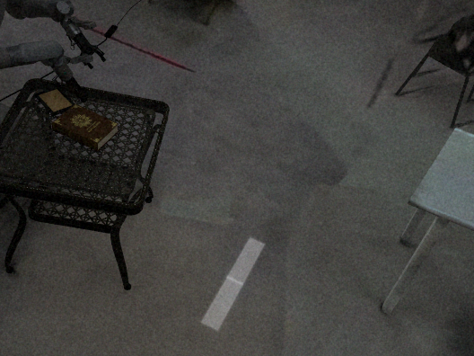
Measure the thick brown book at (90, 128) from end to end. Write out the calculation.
Actual span ≈ 22.4 cm
Endpoints: (61, 115), (111, 139)
Apparent span = √((111 − 61)² + (139 − 115)²) = 55 px
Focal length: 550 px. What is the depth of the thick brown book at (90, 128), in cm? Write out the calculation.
Depth = focal length × actual span / apparent span = 550 × 22.4 / 55 = 224.0 cm
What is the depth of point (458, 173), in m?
2.341
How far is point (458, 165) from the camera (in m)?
2.379
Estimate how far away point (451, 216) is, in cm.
215.6
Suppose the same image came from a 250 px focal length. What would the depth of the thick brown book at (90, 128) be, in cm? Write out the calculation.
Depth = focal length × actual span / apparent span = 250 × 22.4 / 55 = 101.8 cm
